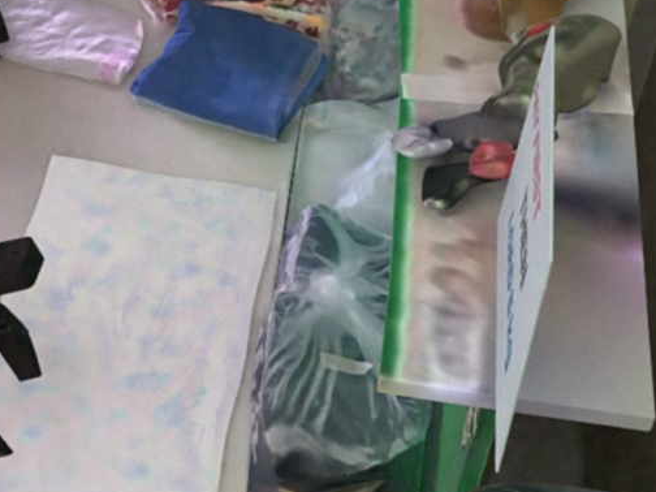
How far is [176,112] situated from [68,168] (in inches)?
7.47

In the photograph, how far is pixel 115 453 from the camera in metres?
1.813

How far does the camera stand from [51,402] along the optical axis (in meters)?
1.852

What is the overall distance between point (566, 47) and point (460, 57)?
5.79 inches

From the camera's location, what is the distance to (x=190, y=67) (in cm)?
223.2

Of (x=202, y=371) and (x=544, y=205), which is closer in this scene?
(x=544, y=205)

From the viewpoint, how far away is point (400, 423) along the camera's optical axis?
1817 mm

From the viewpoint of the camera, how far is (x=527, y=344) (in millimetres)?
1152

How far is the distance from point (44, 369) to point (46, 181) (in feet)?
1.063

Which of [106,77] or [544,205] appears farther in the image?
[106,77]

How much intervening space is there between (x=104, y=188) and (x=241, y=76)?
0.918ft

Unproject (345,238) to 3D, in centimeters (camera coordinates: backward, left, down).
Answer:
(-196.0, -2.2, -0.9)

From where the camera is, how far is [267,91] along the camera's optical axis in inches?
87.77

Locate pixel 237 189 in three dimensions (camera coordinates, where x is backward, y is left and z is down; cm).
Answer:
(-213.3, 12.3, -7.7)

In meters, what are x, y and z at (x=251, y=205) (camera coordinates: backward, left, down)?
(-2.116, 0.103, -0.055)

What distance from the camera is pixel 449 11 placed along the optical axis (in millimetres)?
1633

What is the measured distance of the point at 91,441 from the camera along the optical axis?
5.968 ft

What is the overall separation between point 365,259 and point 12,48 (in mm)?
680

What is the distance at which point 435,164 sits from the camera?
1.450 meters

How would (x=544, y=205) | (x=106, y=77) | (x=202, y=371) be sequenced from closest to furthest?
1. (x=544, y=205)
2. (x=202, y=371)
3. (x=106, y=77)

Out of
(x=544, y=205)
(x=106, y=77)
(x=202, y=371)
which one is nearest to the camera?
(x=544, y=205)

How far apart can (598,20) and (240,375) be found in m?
0.668
